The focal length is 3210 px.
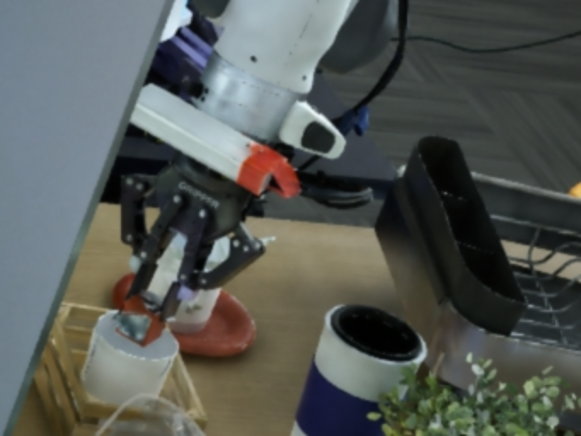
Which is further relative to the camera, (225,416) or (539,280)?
(539,280)

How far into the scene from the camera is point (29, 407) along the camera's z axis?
8.919 feet

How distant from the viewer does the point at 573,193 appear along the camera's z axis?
3.600 meters

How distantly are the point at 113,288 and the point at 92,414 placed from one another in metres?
0.304

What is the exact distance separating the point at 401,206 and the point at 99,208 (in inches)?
11.46

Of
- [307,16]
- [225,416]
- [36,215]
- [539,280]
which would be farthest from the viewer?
[539,280]

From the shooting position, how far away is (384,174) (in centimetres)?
346.3

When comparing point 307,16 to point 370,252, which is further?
point 370,252

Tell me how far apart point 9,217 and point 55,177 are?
3.07 inches

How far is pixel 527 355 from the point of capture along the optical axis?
2.858 meters

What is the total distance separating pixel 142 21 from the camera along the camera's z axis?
2170mm

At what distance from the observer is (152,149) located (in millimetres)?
3331

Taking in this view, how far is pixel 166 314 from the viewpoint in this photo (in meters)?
2.680

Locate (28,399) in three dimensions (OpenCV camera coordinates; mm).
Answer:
(-223, 154, 2730)

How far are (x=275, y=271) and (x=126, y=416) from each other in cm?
46.3

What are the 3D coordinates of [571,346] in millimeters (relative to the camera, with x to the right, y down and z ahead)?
(265, 121, 3036)

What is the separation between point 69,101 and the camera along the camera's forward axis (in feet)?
7.412
